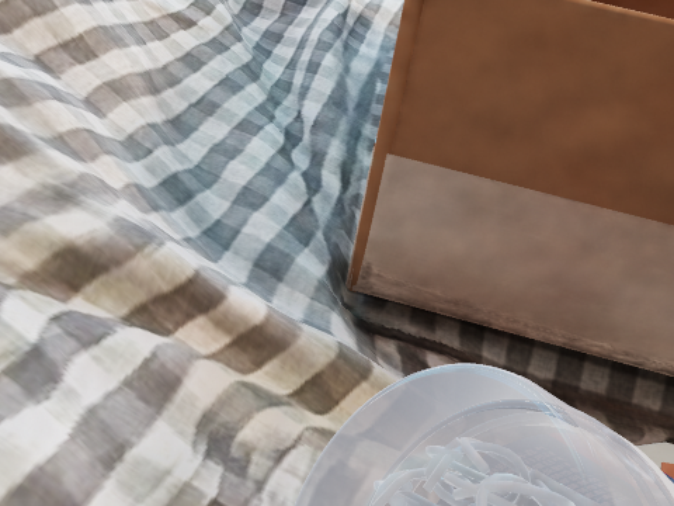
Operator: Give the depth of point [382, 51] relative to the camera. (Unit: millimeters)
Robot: 369 mm.
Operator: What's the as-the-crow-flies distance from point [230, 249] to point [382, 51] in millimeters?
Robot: 196 mm.
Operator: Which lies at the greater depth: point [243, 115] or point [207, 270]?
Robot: Point [243, 115].
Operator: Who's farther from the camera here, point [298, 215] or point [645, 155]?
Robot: Point [298, 215].
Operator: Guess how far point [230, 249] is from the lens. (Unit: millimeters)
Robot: 213 mm.
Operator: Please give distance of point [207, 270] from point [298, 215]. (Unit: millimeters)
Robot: 68 mm.
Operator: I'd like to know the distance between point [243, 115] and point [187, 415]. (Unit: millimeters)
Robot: 156 mm.
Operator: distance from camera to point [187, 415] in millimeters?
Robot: 146 mm.
